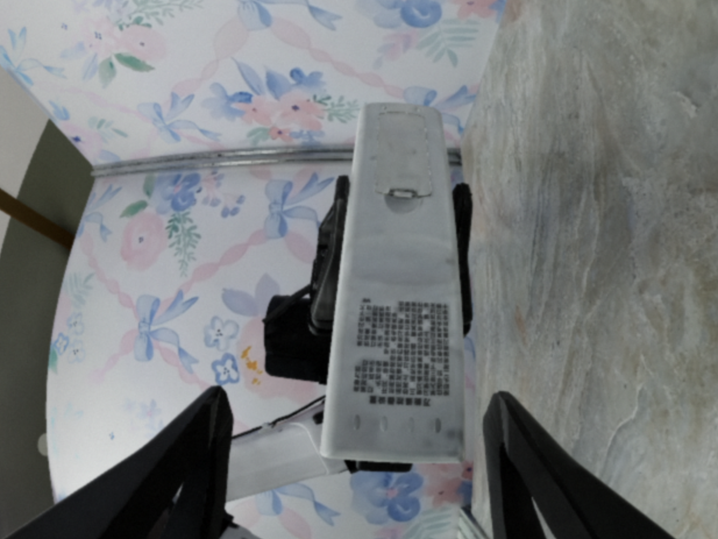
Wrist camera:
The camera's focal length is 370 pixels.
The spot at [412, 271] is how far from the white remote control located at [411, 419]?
The distance is about 5.6 cm.

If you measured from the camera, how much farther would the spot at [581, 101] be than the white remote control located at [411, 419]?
14.6 cm.

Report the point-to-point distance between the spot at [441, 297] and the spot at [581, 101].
Roughly 25.4 cm in a straight line.

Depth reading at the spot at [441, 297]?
The camera is 13.3 cm from the spot at [441, 297].

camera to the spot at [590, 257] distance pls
Close to 26.2 cm.

